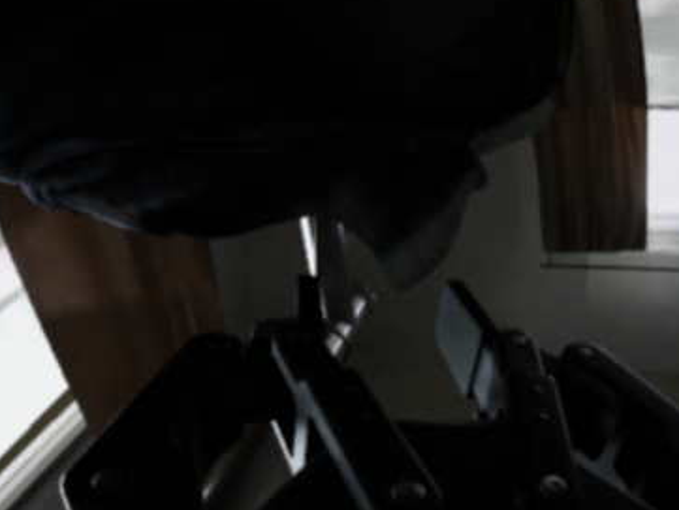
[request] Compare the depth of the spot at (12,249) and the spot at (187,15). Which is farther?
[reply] The spot at (12,249) is more distant.
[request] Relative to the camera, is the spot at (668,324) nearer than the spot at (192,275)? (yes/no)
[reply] no
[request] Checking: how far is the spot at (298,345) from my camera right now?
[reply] It's 0.12 m away.
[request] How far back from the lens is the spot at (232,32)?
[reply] The depth is 0.19 m.
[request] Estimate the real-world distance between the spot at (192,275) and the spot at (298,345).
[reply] It's about 1.38 m.
